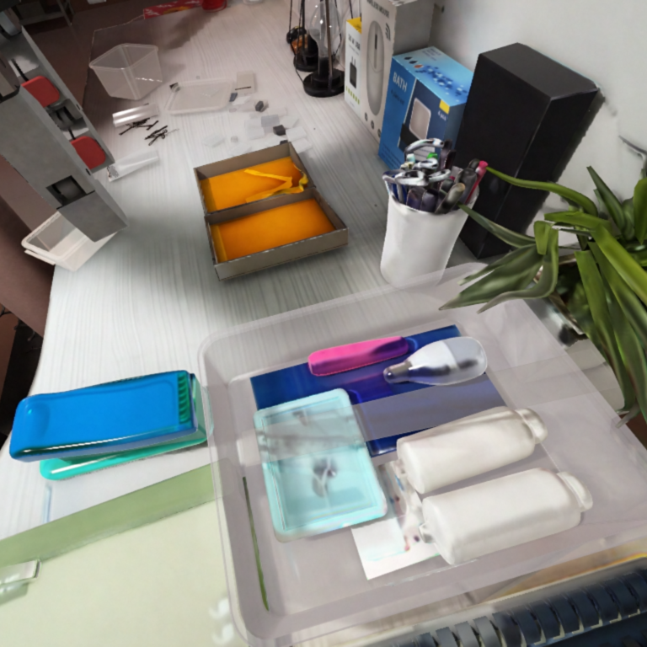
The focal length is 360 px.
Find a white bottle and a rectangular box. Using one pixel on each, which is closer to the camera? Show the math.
White bottle: pixel (445, 453), depth ≈ 29.6 cm
Rectangular box: pixel (281, 201), depth ≈ 55.1 cm
Depths: 29.6 < 55.1
Answer: white bottle
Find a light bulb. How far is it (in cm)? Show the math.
Position in the image: (448, 360)
Opposite edges: (384, 375), (484, 352)
Span in pixels = √((484 − 384)² + (375 − 352)²) = 103 px
True span ≈ 9.3 cm
Distance from the camera = focal length × true span ÷ span in pixels = 360 × 9.3 ÷ 103 = 32.5 cm
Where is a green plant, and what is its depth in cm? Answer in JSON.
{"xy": [622, 322], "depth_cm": 24.9}
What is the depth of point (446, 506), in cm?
27.7
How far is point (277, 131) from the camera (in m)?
0.681
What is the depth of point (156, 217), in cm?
59.3
